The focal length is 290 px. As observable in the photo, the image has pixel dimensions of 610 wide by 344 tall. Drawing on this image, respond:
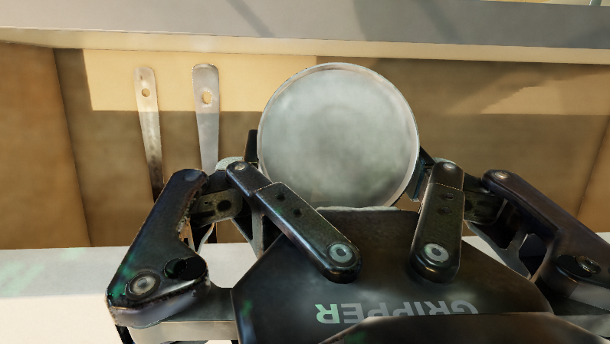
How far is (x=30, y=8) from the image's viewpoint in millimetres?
128

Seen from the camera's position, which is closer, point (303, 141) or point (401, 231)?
point (401, 231)

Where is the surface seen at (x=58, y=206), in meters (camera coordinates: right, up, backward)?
(-0.236, -0.032, -0.261)

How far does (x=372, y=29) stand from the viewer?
15.5 centimetres

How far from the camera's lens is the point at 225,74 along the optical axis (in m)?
0.28

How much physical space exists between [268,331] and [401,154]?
0.10 metres

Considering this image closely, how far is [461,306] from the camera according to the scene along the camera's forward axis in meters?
0.07

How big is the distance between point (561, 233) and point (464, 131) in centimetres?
26.8

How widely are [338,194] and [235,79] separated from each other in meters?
0.20

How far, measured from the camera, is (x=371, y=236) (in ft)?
0.30

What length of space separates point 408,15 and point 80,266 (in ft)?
0.72

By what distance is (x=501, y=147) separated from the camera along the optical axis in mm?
350

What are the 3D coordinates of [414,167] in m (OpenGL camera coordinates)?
(0.050, 0.002, -0.137)

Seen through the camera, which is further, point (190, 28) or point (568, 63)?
point (568, 63)

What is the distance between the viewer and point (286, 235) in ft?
0.29

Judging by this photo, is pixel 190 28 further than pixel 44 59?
No

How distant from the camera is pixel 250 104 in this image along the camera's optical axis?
11.45 inches

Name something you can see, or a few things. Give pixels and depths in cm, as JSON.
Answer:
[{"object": "steel utensil", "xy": [147, 103], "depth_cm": 27.2}, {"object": "metal utensil", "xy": [208, 73], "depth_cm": 27.3}]
